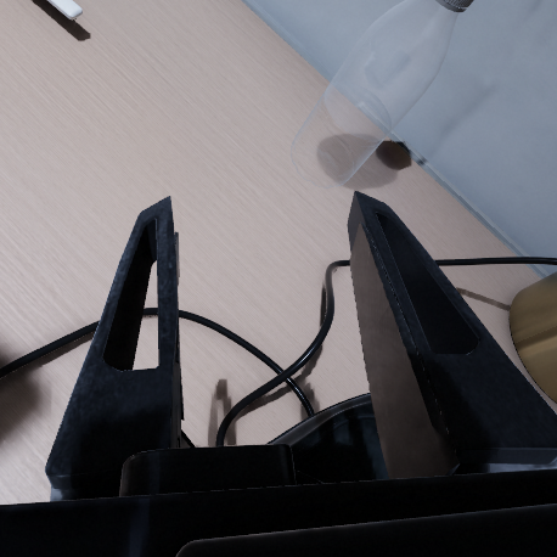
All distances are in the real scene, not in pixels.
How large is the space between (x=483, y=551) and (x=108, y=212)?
1.060 ft

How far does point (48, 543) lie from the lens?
46 millimetres

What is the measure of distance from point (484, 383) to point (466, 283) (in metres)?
0.39

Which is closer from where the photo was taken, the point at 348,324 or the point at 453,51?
the point at 348,324

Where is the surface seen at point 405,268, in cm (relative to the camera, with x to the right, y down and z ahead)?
(2.6, -0.2, 10.7)

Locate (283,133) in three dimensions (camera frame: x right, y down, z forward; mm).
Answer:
(4, -127, 435)

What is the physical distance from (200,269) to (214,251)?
0.02 meters

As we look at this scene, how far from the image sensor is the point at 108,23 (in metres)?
0.41

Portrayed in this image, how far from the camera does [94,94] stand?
0.37 metres

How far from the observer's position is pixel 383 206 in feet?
0.38

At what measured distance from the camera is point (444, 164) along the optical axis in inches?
19.10

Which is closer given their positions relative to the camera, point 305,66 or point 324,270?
point 324,270

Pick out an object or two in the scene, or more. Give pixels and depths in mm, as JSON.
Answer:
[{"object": "clear water bottle", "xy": [398, 78], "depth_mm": 322}]

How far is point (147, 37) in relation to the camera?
0.42 metres

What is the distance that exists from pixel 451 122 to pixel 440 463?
0.44 m

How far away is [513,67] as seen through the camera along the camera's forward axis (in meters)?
0.41

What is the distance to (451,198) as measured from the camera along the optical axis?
49.0 centimetres

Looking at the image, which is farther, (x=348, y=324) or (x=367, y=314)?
(x=348, y=324)
